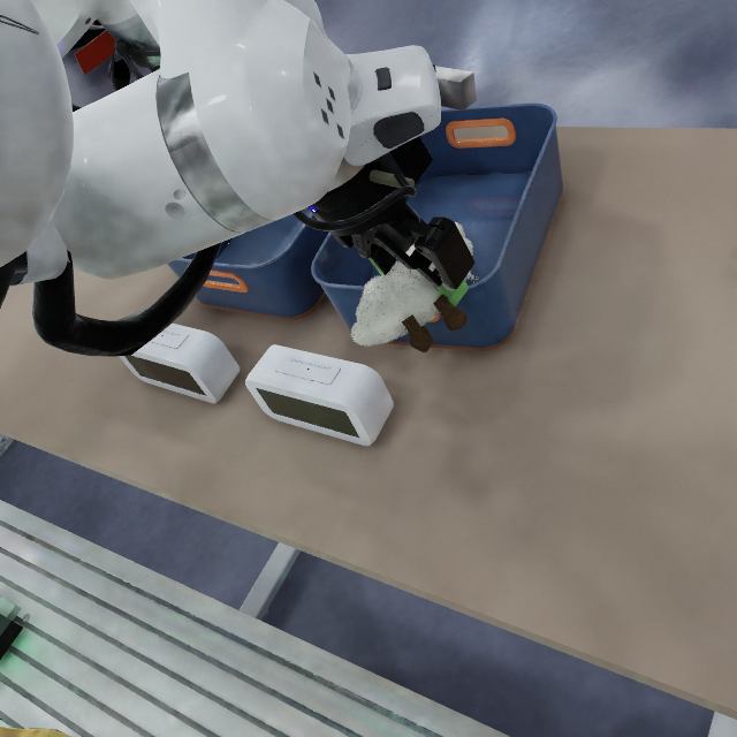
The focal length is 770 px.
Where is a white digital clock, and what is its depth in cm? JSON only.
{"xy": [349, 393], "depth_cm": 68.9}
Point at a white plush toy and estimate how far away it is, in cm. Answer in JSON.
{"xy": [393, 299], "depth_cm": 63.2}
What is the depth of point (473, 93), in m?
0.573
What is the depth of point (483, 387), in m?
0.731
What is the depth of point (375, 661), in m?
1.526
